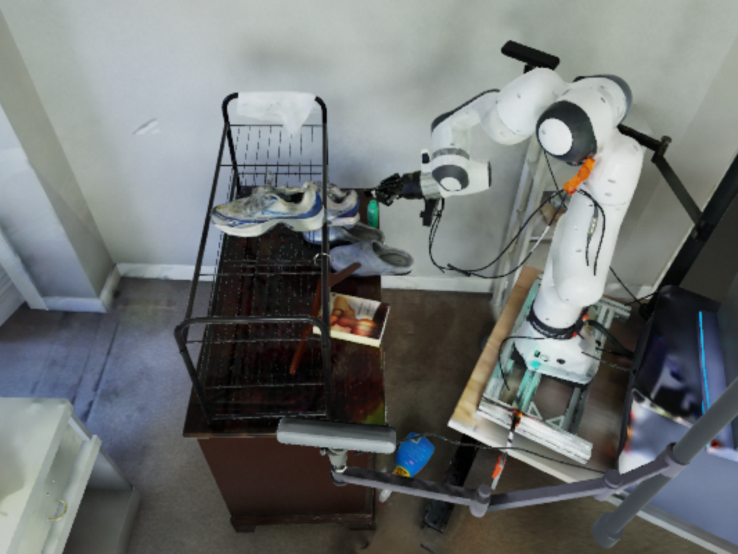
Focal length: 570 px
Nearer to camera: pixel (x=319, y=467), or pixel (x=195, y=418)?

pixel (x=195, y=418)

From this vantage point, how far off is the book located at (x=351, y=323)?

5.1 ft

What depth does the camera see the white cloth located at (x=262, y=104) at?

5.3 ft

Tell me how far into the scene the black metal shoe rack located at (x=180, y=340) sits, measured from the camera.

3.7 ft

Where along the depth axis is pixel (x=261, y=103), counting from the camera?

5.3 ft

By how much does the camera's distance to pixel (x=93, y=531) exceed its distance to pixel (x=389, y=198)?

1.2 ft

